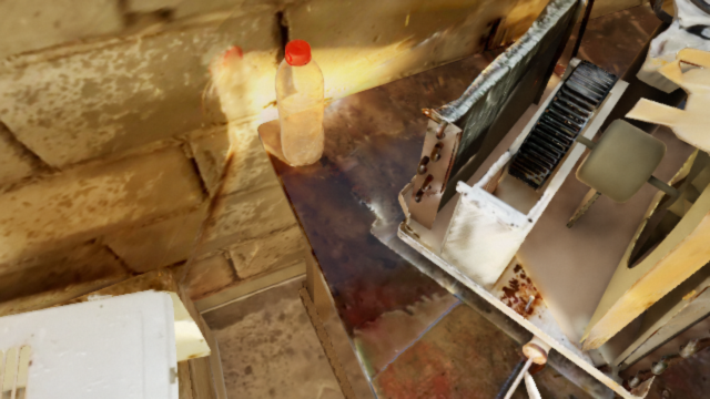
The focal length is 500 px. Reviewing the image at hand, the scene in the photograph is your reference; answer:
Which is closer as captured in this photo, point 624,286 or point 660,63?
point 624,286

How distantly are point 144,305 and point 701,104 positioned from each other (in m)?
0.630

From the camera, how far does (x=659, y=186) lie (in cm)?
59.7

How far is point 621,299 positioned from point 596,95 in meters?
0.227

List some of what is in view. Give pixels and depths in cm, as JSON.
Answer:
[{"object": "dirty appliance", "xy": [620, 256], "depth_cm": 68.1}, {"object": "plastic bottle", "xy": [303, 103], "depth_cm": 64.8}]

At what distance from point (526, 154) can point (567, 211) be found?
0.573 ft

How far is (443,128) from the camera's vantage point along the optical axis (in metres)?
0.519

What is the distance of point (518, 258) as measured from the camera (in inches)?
26.31

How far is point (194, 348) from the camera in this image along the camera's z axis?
80.2cm

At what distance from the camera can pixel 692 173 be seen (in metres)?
0.614

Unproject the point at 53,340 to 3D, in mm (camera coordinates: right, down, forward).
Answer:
(-343, 161, 566)

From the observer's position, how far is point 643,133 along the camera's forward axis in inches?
23.11

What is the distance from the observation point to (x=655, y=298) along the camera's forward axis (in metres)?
0.486

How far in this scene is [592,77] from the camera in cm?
57.8

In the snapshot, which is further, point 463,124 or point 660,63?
point 660,63

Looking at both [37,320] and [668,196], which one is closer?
[37,320]

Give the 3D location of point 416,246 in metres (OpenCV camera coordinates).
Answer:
(0.081, 0.062, 0.657)
